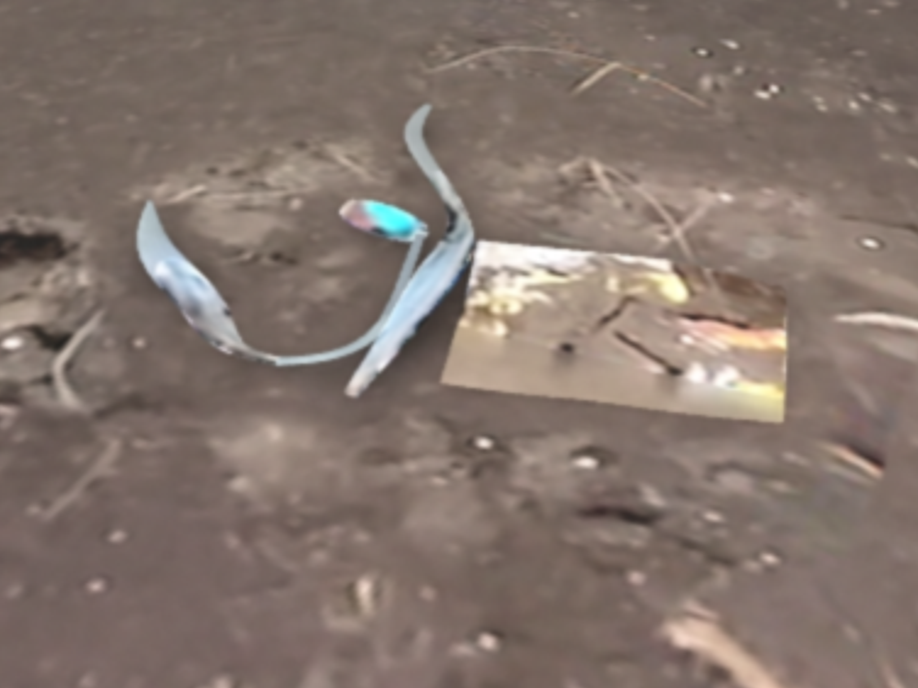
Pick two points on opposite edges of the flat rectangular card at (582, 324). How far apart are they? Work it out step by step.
Physical span ≈ 7.6 cm
Edge pixels: (461, 310), (785, 349)
Span in pixels = sqrt((785 - 461)^2 + (349 - 310)^2) = 326 px
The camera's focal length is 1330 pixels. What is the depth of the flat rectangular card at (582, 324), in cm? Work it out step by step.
Depth = focal length * physical span / span in pixels = 1330 * 7.6 / 326 = 31.0 cm
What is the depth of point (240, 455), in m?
0.278
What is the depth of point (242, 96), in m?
0.401
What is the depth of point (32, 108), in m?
0.392
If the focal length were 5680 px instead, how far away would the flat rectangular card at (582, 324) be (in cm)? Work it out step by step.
Depth = focal length * physical span / span in pixels = 5680 * 7.6 / 326 = 132.4 cm
